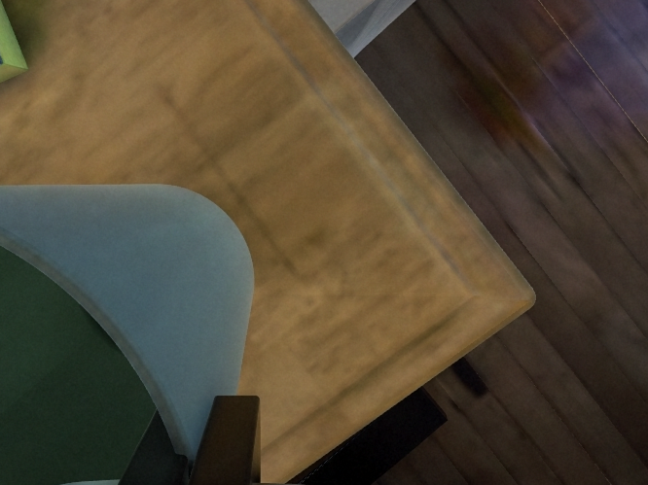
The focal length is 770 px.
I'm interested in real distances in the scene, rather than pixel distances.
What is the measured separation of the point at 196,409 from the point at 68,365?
0.388 ft

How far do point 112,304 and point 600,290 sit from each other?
1.154 m

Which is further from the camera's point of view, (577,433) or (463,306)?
(577,433)

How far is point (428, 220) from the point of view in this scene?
0.270 meters

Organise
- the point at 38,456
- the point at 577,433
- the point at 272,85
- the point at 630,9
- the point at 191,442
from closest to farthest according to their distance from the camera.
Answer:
the point at 191,442
the point at 38,456
the point at 272,85
the point at 630,9
the point at 577,433

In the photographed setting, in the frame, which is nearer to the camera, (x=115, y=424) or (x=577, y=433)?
(x=115, y=424)

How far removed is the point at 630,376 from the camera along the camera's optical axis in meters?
1.174

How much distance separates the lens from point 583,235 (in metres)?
1.156

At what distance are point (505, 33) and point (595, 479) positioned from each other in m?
0.681

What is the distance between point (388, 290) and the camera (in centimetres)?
27.2

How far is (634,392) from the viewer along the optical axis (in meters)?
1.177

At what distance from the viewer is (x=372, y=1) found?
12.89 inches

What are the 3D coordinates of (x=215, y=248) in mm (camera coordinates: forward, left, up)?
(172, 24, -1)

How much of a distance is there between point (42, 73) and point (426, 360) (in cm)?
17.2

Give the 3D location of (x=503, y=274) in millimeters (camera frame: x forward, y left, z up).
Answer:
(273, -62, -11)

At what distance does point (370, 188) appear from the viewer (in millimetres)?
269

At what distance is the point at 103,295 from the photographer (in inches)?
3.73

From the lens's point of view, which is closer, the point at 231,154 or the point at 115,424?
the point at 115,424

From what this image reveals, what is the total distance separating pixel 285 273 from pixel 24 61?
0.397 ft

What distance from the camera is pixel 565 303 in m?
1.169

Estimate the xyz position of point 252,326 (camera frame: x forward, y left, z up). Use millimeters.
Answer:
(277, 26, -30)

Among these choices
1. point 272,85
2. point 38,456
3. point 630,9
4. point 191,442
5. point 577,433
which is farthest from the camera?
point 577,433
